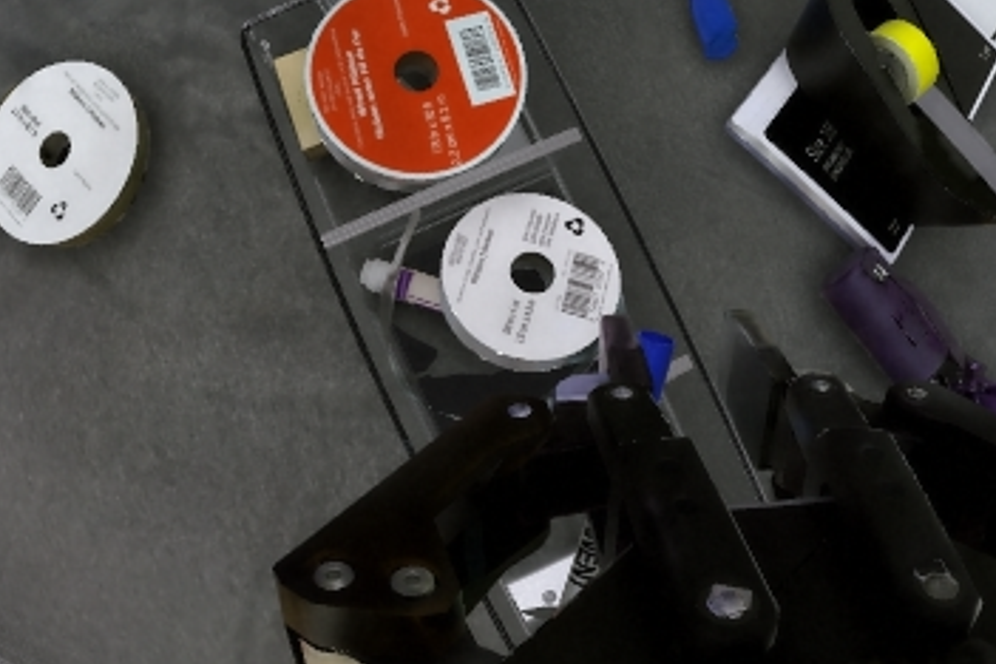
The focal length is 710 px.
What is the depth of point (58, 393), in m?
0.307
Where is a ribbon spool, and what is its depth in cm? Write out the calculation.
Pixel: (554, 242)
Edges: (440, 278), (621, 286)
Size in pixels = sqrt((621 - 440)^2 + (286 - 278)^2) = 181 px
Real size: about 8.2 cm
Distance = focal length * real size / size in pixels = 710 * 8.2 / 181 = 32.2 cm
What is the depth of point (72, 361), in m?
0.310
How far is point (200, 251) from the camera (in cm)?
32.9
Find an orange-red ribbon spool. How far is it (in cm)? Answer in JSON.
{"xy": [435, 126], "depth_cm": 30.5}
